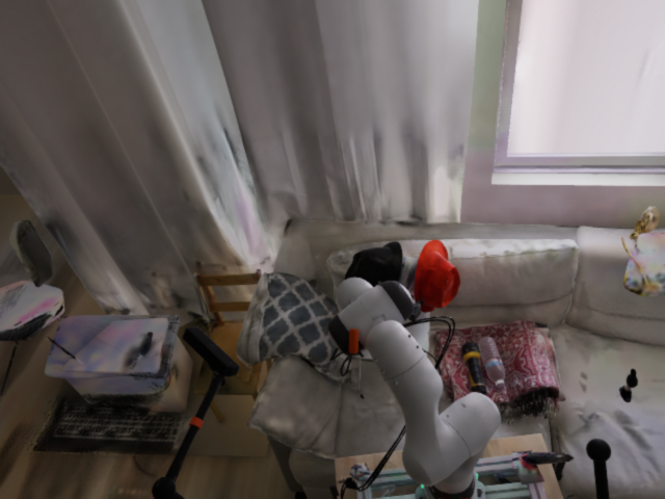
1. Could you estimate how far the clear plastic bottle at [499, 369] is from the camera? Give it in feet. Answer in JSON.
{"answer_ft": 6.7}
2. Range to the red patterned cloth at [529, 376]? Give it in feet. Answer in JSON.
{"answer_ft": 6.5}
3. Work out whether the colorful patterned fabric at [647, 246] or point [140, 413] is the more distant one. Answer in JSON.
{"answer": "point [140, 413]"}
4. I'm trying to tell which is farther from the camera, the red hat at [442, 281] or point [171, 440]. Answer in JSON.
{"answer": "point [171, 440]"}
